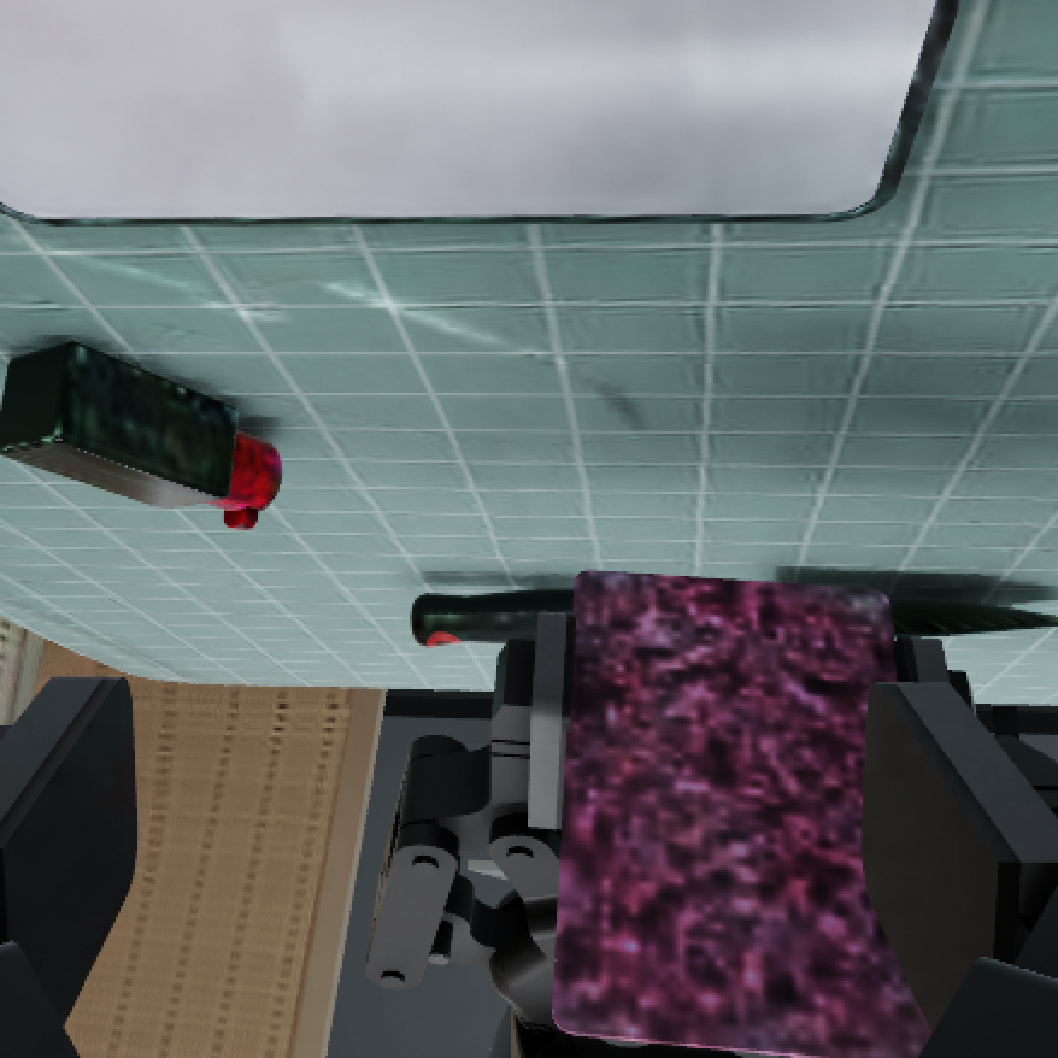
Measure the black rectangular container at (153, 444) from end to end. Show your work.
Physical span ≈ 10.7 cm
Endpoints: (4, 387), (281, 479)
Apparent span = √((281 - 4)² + (479 - 387)²) = 292 px
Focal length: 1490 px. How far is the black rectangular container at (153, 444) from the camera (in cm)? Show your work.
Distance = focal length × physical span / apparent span = 1490 × 10.7 / 292 = 54.6 cm
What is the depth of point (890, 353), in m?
0.455
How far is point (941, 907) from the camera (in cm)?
12.0
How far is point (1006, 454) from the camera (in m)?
0.537
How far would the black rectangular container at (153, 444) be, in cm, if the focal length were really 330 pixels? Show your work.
Distance = focal length × physical span / apparent span = 330 × 10.7 / 292 = 12.1 cm
